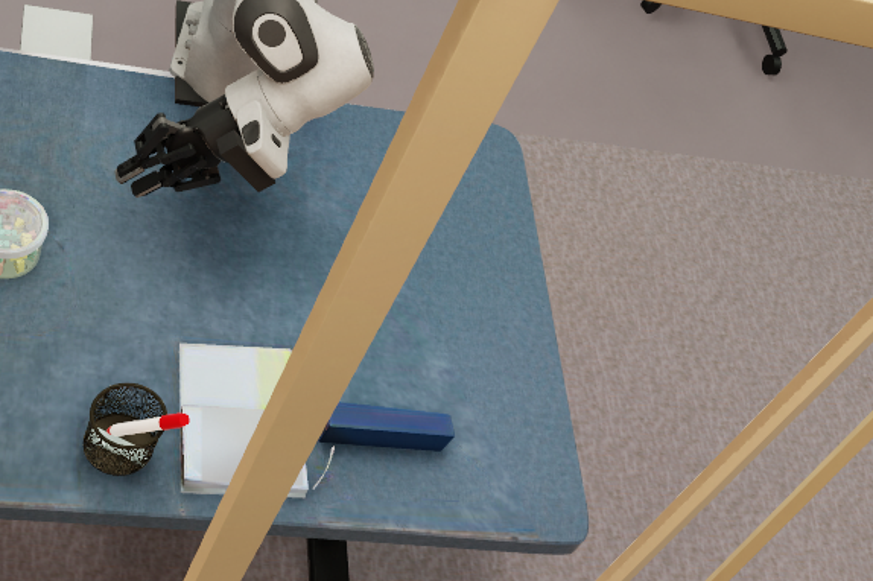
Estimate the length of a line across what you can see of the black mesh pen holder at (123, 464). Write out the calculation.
Actual size ≈ 11.4 cm
Opposite edges: (114, 475), (135, 383)
Size in pixels = √((135 - 114)² + (475 - 383)²) = 94 px
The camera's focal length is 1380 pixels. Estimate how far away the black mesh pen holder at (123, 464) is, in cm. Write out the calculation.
Depth = focal length × actual size / size in pixels = 1380 × 11.4 / 94 = 167.4 cm
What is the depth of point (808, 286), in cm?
330.3
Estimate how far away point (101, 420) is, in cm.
165.8
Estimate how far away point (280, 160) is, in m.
1.663
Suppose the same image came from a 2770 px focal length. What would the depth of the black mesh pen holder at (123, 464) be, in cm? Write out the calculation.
Depth = focal length × actual size / size in pixels = 2770 × 11.4 / 94 = 335.9 cm
